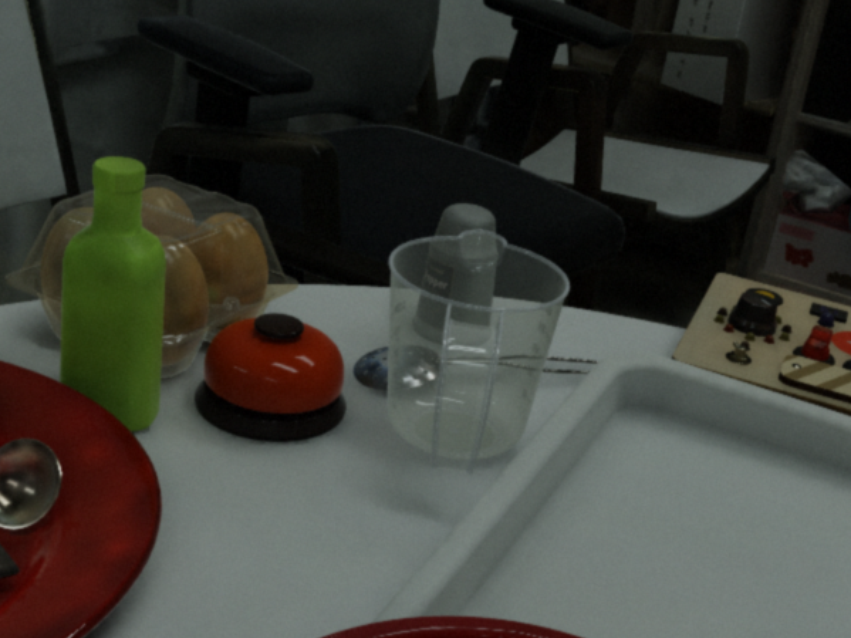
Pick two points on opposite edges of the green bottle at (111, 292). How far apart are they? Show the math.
Real size ≈ 4.2 cm
Edges: (62, 291), (164, 294)
Apparent size = √((164 − 62)² + (294 − 291)²) = 102 px
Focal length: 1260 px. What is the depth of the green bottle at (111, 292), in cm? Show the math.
Depth = focal length × real size ÷ apparent size = 1260 × 4.2 ÷ 102 = 51.9 cm
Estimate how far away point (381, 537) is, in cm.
52.3
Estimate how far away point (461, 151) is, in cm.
188.3
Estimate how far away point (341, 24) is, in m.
1.785
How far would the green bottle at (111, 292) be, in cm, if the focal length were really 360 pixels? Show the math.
Depth = focal length × real size ÷ apparent size = 360 × 4.2 ÷ 102 = 14.8 cm
